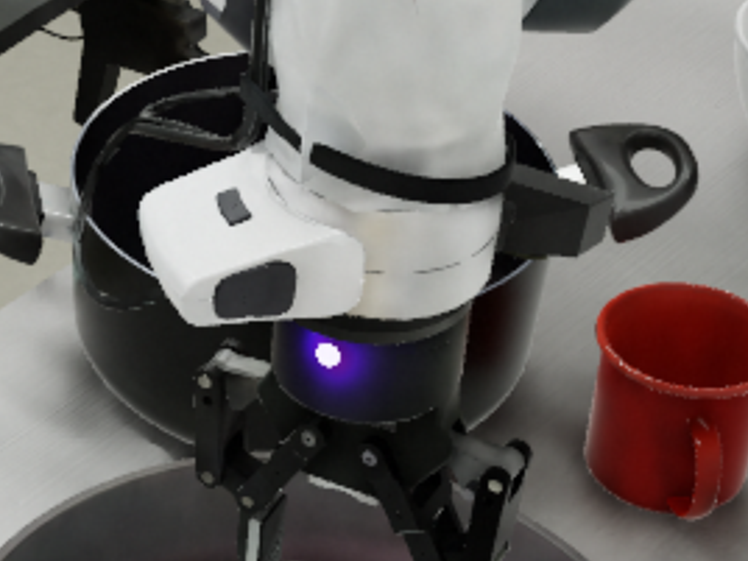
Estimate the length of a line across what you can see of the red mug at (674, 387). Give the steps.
Actual span ≈ 11.6 cm
Opposite edges: (636, 507), (708, 285)
Span in pixels = √((708 - 636)² + (507 - 285)²) = 233 px
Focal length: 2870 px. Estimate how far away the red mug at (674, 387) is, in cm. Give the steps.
Distance from the camera = focal length · actual span / span in pixels = 2870 · 11.6 / 233 = 142.9 cm
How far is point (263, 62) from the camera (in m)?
1.044
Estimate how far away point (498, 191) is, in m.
1.034
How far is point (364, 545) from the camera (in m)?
1.340
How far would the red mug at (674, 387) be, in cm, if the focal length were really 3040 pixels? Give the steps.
Distance from the camera = focal length · actual span / span in pixels = 3040 · 11.6 / 233 = 151.3 cm
